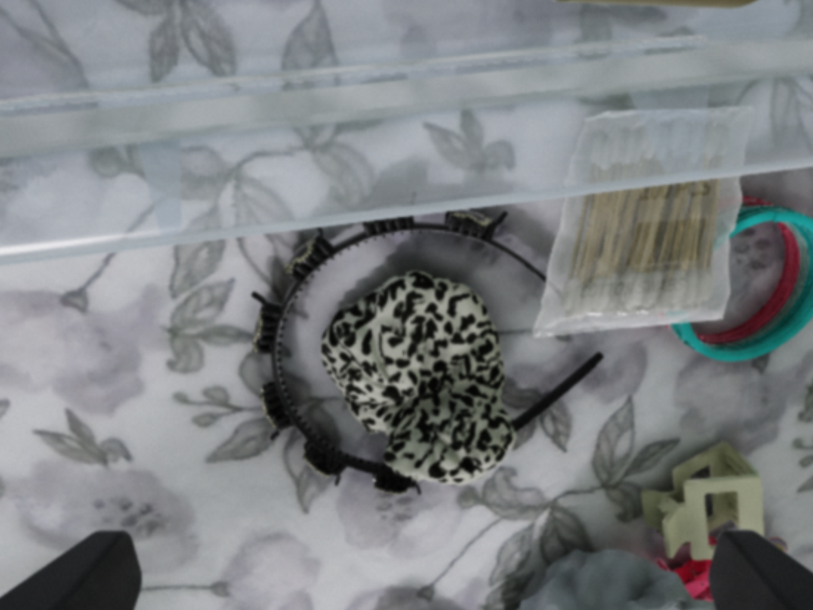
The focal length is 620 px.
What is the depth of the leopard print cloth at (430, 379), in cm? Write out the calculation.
Actual size ≈ 8.1 cm
Endpoints: (376, 288), (486, 473)
Size in the image = √((486 - 376)² + (473 - 288)²) = 215 px
Distance from the camera = focal length · actual size / size in the image = 620 · 8.1 / 215 = 23.4 cm
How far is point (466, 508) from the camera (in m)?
0.302
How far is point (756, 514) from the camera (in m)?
0.292
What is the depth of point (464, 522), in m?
0.305
